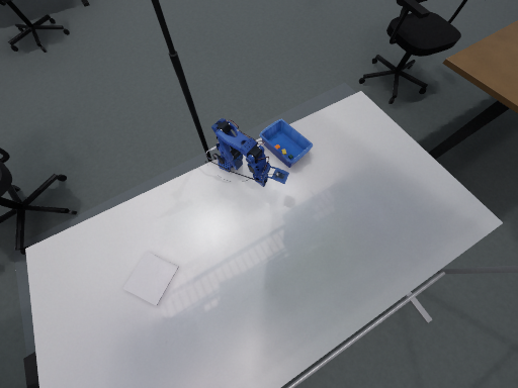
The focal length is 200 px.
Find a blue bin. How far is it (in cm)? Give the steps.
Pixel: (290, 135)
Opposite edges: (273, 153), (296, 130)
Size in the image = √((296 - 273)² + (153 - 130)²) = 33 px
Actual size ≈ 14.2 cm
Depth = focal length × actual size / size in the image = 200 × 14.2 / 33 = 86.1 cm
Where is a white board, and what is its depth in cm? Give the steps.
Pixel: (151, 269)
Opposite edges: (135, 268), (167, 286)
Size in the image = √((167 - 135)² + (286 - 268)²) = 37 px
Actual size ≈ 13.4 cm
Depth = focal length × actual size / size in the image = 200 × 13.4 / 37 = 72.4 cm
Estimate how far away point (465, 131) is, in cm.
127.1
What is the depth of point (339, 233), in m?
0.745
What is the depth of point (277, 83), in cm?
210.0
